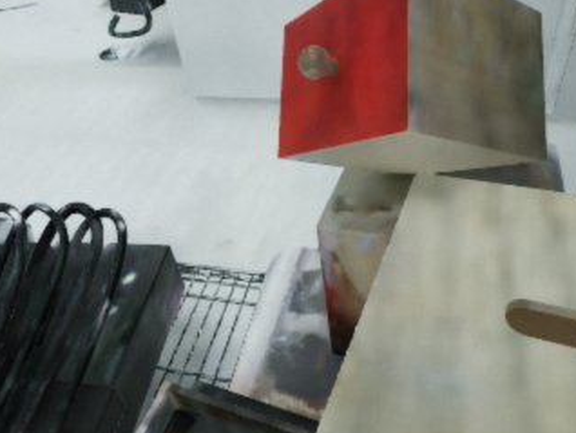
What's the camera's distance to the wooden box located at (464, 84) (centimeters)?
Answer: 22.9 cm
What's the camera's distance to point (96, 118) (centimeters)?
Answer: 123.6 cm
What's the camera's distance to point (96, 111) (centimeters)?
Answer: 126.3 cm
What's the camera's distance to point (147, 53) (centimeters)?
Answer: 149.7 cm
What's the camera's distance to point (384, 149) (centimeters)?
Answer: 25.7 cm
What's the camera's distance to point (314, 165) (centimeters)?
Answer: 101.0 cm
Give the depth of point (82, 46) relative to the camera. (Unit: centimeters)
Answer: 158.7 cm
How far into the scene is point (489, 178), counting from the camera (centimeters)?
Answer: 32.9 cm
